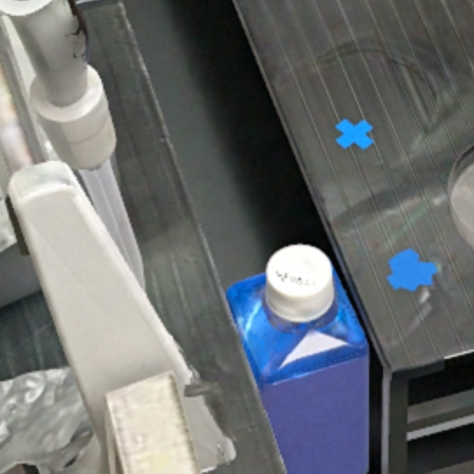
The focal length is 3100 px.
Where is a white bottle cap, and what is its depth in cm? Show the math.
Pixel: (296, 282)
Edge pixels: (299, 245), (299, 321)
Span in the image = 321 - 245 = 76 px
Physical span ≈ 4.5 cm
Depth = focal length · physical span / span in the image = 3100 · 4.5 / 76 = 183.6 cm
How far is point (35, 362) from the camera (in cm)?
181.3
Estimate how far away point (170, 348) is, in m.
1.544
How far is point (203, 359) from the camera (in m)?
1.823
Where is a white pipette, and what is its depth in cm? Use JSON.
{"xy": [60, 83], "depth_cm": 155.0}
